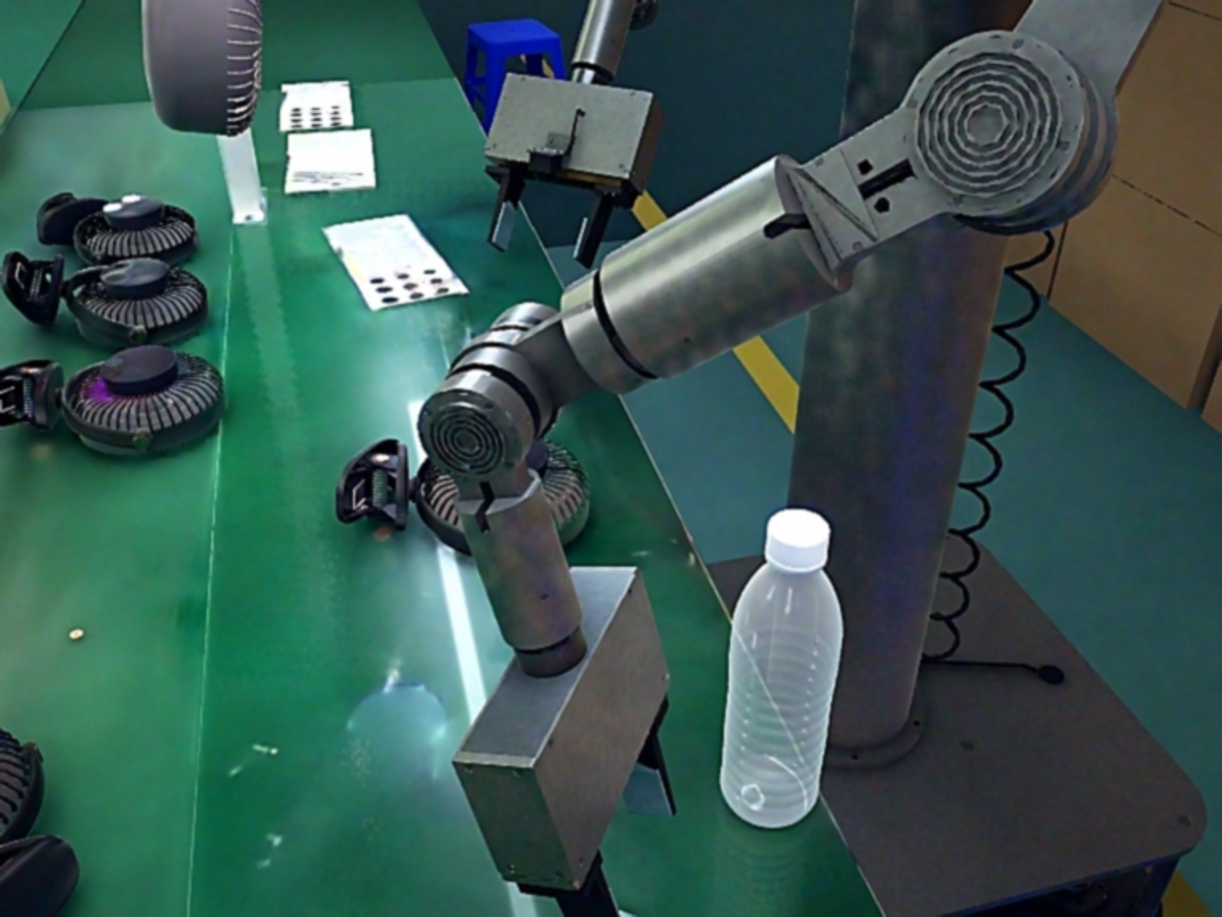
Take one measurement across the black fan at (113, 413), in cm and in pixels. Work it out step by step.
Physical span: about 10.2 cm
Edges: (107, 359), (118, 455)
Span in pixels = sqrt((118 - 107)^2 + (455 - 359)^2) = 97 px
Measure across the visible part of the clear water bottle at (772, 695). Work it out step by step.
Physical span: about 6.2 cm
Edges: (729, 689), (830, 703)
Span in pixels = sqrt((830 - 729)^2 + (703 - 689)^2) = 102 px
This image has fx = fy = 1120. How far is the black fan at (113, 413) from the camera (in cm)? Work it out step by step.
Distance from the camera = focal length * physical span / span in pixels = 1120 * 10.2 / 97 = 117.8 cm
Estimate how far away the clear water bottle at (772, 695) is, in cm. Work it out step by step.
Distance from the camera = focal length * physical span / span in pixels = 1120 * 6.2 / 102 = 68.1 cm
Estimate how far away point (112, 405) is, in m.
1.10
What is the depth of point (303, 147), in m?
1.84
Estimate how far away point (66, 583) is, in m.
0.95
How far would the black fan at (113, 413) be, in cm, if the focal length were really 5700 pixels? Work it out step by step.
Distance from the camera = focal length * physical span / span in pixels = 5700 * 10.2 / 97 = 599.4 cm
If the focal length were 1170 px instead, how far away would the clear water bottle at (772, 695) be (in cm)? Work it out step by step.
Distance from the camera = focal length * physical span / span in pixels = 1170 * 6.2 / 102 = 71.1 cm
